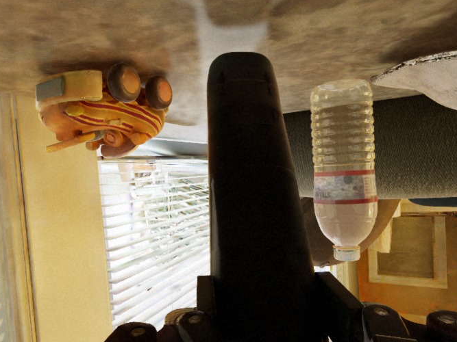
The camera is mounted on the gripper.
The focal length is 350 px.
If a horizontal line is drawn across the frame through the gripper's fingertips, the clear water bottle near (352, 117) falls above it.
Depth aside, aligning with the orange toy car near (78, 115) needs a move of 11.9 centimetres to the left and 8.8 centimetres up.
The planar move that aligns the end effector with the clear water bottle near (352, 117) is 12.7 centimetres to the right and 9.2 centimetres up.
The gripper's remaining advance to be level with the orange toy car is 11.3 centimetres.
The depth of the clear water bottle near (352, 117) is 34.9 centimetres.
